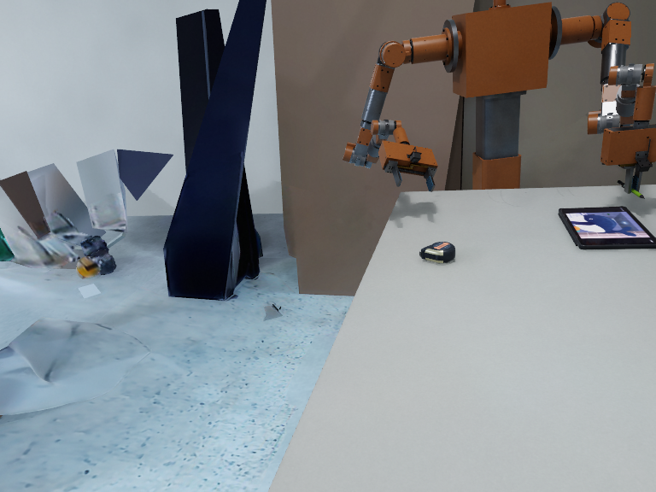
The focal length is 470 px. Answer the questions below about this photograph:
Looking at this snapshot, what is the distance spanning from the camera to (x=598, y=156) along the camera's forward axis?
238.6 cm

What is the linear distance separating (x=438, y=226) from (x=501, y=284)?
1.196 ft

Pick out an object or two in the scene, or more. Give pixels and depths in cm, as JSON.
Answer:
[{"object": "tablet", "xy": [628, 233], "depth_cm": 113.8}]

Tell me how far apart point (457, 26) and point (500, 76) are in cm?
22.5

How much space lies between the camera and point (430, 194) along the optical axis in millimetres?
1615

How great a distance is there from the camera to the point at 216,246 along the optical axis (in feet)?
9.026

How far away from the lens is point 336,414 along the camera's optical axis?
72.4cm

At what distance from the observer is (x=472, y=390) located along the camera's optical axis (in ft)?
2.413

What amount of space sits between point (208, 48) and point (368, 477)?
8.615 ft

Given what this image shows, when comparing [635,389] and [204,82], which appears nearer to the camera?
[635,389]

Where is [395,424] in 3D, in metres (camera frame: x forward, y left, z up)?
(0.692, -0.098, -0.260)

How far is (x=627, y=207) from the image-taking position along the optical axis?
1.313 metres

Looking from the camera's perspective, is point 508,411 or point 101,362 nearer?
point 508,411

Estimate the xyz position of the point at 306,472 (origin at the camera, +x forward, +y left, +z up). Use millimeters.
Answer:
(633, 29, -303)

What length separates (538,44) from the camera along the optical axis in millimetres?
1528

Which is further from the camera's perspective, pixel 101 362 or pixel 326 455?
pixel 101 362

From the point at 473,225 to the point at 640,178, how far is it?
43.7cm

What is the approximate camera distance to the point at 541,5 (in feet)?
4.866
